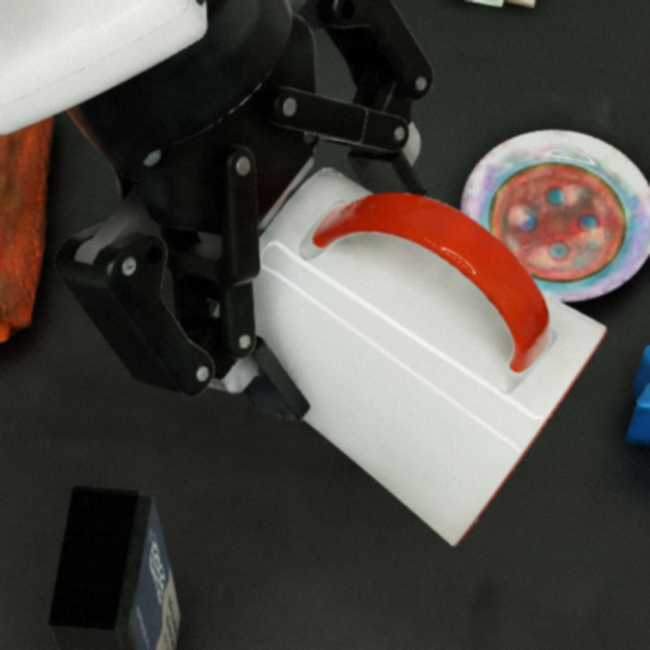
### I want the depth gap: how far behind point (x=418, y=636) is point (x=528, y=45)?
131 mm

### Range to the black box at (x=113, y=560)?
714 mm

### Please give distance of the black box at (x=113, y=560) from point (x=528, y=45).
372 mm

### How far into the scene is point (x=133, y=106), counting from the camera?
584 mm

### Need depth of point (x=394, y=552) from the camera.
848 mm

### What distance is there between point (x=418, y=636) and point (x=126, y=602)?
168 mm

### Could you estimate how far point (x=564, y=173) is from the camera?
925 mm

